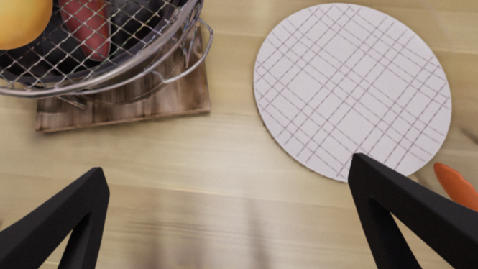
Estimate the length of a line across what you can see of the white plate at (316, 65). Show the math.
Real span ~ 25.2 cm
Edge pixels: (255, 101), (446, 81)
Span in pixels = sqrt((446 - 255)**2 + (101 - 81)**2) = 192 px
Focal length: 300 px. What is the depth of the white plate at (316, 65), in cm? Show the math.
Distance = focal length * real span / span in pixels = 300 * 25.2 / 192 = 39.4 cm
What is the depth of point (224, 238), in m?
0.340
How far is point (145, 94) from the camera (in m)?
0.378
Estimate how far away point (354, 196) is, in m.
0.107
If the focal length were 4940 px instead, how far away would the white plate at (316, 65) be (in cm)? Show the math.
Distance = focal length * real span / span in pixels = 4940 * 25.2 / 192 = 648.4 cm
